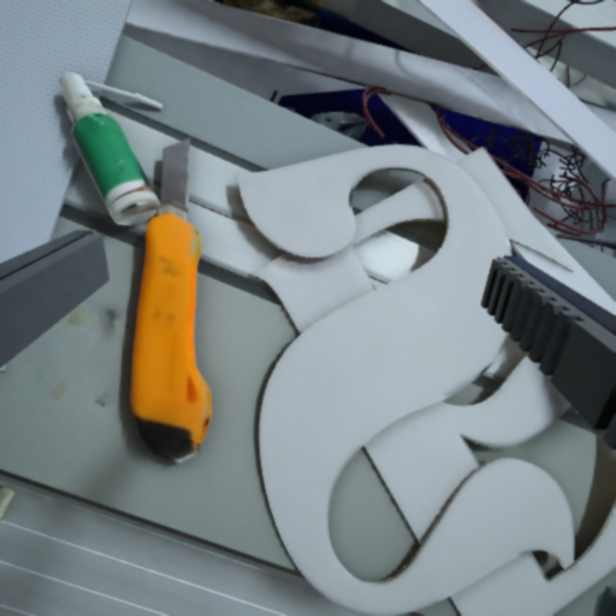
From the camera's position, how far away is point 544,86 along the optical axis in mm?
319

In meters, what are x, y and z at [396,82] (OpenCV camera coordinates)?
(0.081, -0.207, 0.370)

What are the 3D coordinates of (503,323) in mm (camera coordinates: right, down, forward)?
(43, 3, 88)

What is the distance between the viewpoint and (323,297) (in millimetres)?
271

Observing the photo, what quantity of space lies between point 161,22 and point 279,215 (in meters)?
0.27

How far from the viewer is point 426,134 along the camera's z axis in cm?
34.7

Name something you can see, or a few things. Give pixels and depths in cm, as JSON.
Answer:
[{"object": "orange utility knife", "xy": [159, 335], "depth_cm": 23.8}, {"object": "green bottle", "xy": [132, 199], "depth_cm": 23.8}, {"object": "long white strip", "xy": [603, 143], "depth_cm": 32.3}]

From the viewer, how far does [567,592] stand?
26.0cm

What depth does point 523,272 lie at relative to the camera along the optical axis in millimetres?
87

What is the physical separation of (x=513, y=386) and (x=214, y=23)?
16.19 inches

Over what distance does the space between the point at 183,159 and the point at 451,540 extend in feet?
0.99

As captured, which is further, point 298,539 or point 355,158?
point 355,158

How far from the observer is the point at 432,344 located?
26.8 cm

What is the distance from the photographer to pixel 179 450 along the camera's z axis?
23.1 centimetres

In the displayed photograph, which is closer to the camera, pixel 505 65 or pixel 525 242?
pixel 525 242

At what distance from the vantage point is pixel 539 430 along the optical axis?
271 millimetres

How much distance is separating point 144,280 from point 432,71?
0.32 m
